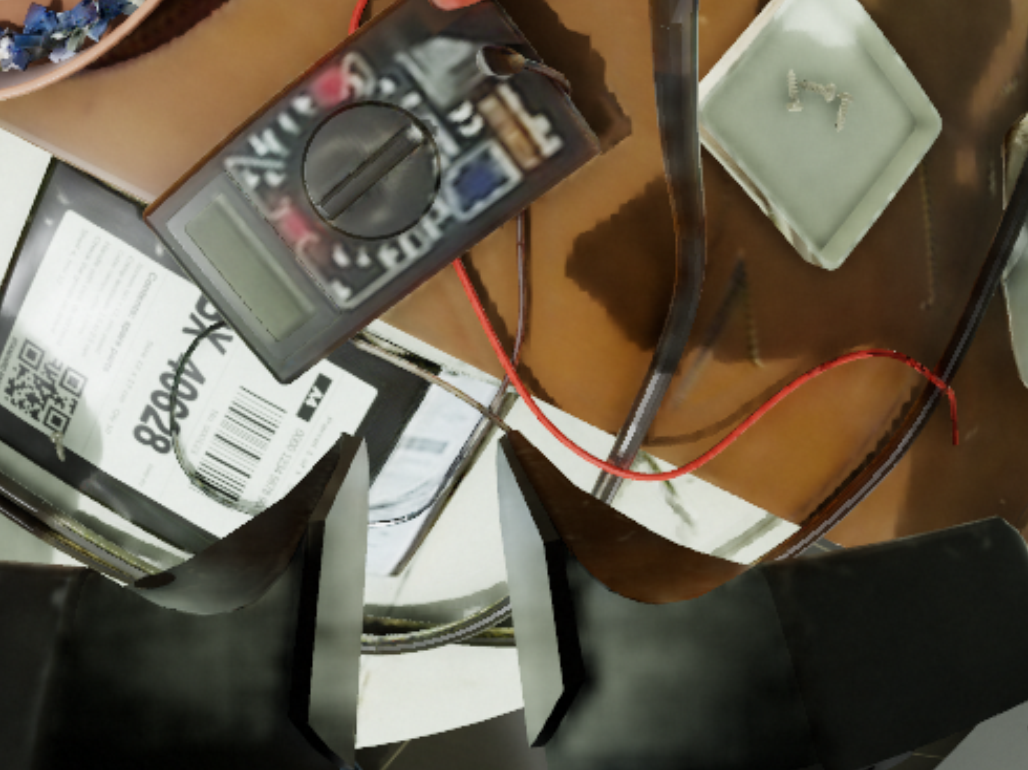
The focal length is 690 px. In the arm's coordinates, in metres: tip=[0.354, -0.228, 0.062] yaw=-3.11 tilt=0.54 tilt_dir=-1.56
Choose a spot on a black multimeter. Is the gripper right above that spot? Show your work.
Black multimeter: pixel (338, 139)
Where the gripper would land: (420, 309)
Offset right in the picture ≈ -0.021 m
Offset up in the picture ≈ 0.058 m
Picture right, in the arm's axes = (cos(yaw), sin(yaw)) = (cos(-3.11), sin(-3.11)) = (-1.000, -0.032)
Picture up, in the arm's axes = (-sin(yaw), cos(yaw)) = (0.032, -1.000)
Move = offset right × picture right + offset up × picture up = -0.021 × (-1.000, -0.032) + 0.058 × (0.032, -1.000) = (0.023, -0.057) m
Target = tip + move = (0.354, -0.228) + (0.023, -0.057) = (0.377, -0.285) m
Length of the move = √(0.023² + (-0.057)²) = 0.061 m
Lined up (within 0.02 m)? 0.061 ≥ 0.02, so no
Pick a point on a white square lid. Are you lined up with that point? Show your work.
White square lid: pixel (840, 185)
Where the gripper would land: (420, 309)
Offset right in the picture ≈ 0.157 m
Offset up in the picture ≈ 0.043 m
Picture right, in the arm's axes = (cos(yaw), sin(yaw)) = (cos(-3.11), sin(-3.11)) = (-1.000, -0.032)
Picture up, in the arm's axes = (-sin(yaw), cos(yaw)) = (0.032, -1.000)
Move = offset right × picture right + offset up × picture up = 0.157 × (-1.000, -0.032) + 0.043 × (0.032, -1.000) = (-0.156, -0.048) m
Target = tip + move = (0.354, -0.228) + (-0.156, -0.048) = (0.198, -0.276) m
Length of the move = √((-0.156)² + (-0.048)²) = 0.163 m
Lined up (within 0.02 m)? 0.163 ≥ 0.02, so no
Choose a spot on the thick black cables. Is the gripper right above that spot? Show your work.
Thick black cables: pixel (861, 487)
Where the gripper would land: (420, 309)
Offset right in the picture ≈ 0.181 m
Offset up in the picture ≈ -0.079 m
Picture right, in the arm's axes = (cos(yaw), sin(yaw)) = (cos(-3.11), sin(-3.11)) = (-1.000, -0.032)
Picture up, in the arm's axes = (-sin(yaw), cos(yaw)) = (0.032, -1.000)
Move = offset right × picture right + offset up × picture up = 0.181 × (-1.000, -0.032) + (-0.079) × (0.032, -1.000) = (-0.184, 0.073) m
Target = tip + move = (0.354, -0.228) + (-0.184, 0.073) = (0.170, -0.155) m
Length of the move = √((-0.184)² + 0.073²) = 0.198 m
Lined up (within 0.02 m)? 0.198 ≥ 0.02, so no
